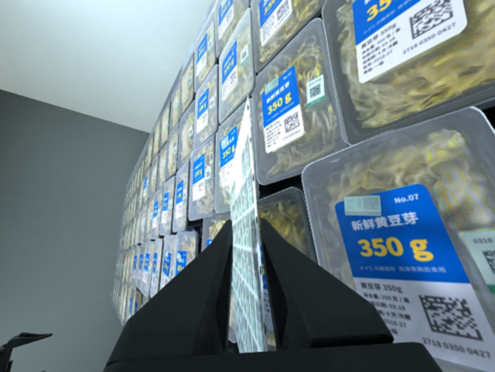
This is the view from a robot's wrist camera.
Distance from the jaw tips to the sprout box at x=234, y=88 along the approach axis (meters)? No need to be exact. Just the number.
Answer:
0.28
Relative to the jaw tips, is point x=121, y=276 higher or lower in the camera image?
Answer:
lower
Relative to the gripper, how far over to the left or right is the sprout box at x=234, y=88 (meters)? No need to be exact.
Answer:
left: 0.01
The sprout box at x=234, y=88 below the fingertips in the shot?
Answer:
no
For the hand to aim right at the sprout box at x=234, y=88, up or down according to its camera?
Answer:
up
